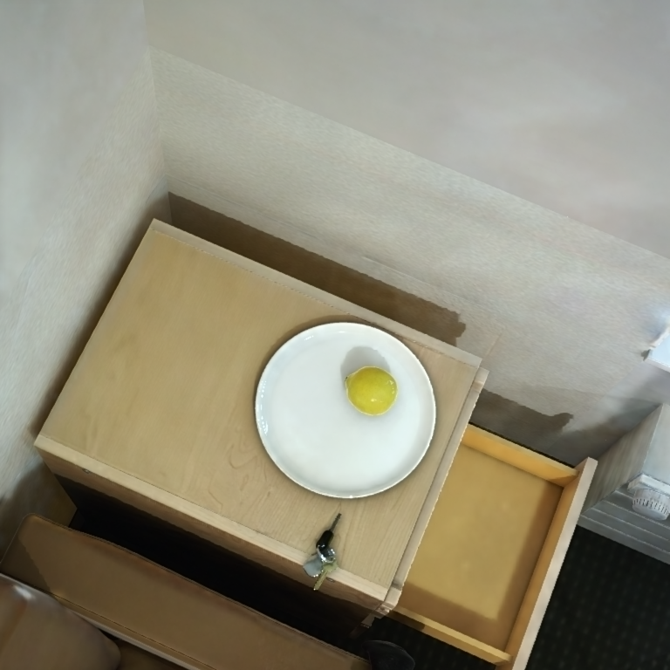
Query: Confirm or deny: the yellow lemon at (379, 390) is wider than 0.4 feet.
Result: no
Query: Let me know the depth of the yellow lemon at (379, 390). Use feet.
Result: roughly 5.5 feet
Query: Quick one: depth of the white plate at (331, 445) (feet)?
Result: roughly 5.6 feet
